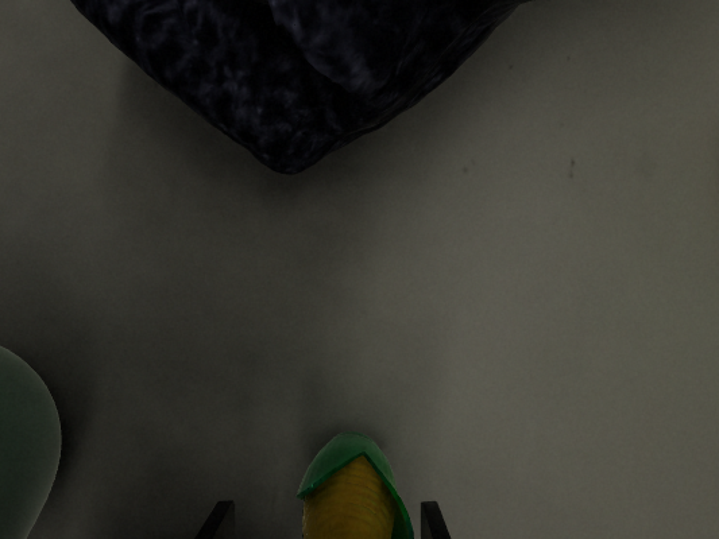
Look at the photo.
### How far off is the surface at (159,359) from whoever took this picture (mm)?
Roughly 203 millimetres from the viewpoint.

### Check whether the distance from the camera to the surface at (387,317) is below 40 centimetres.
yes

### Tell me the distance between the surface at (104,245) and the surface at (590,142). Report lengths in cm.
About 26.7 centimetres, straight-line.

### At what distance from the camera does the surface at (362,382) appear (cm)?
Roughly 20.0 centimetres from the viewpoint.

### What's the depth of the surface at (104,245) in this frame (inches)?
Approximately 8.0 inches.

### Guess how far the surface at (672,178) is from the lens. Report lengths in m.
About 0.194 metres from the camera.

